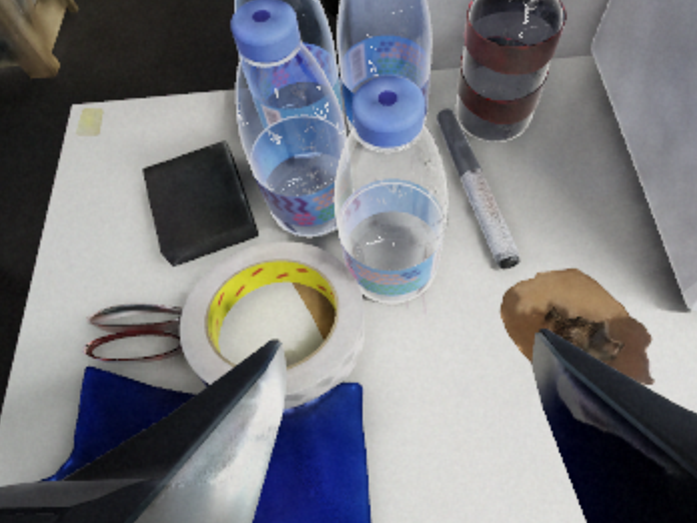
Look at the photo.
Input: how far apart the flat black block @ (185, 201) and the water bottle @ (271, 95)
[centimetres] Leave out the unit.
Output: 14.3
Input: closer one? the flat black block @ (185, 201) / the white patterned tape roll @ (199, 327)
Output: white patterned tape roll
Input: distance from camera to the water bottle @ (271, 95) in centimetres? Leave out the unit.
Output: 26.4
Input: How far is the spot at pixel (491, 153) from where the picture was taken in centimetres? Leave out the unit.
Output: 39.6
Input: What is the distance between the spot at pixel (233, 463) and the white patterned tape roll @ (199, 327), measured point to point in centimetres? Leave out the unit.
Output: 22.8
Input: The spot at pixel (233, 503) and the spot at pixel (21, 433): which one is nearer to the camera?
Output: spot at pixel (233, 503)
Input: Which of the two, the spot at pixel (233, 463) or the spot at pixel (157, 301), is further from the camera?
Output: spot at pixel (157, 301)
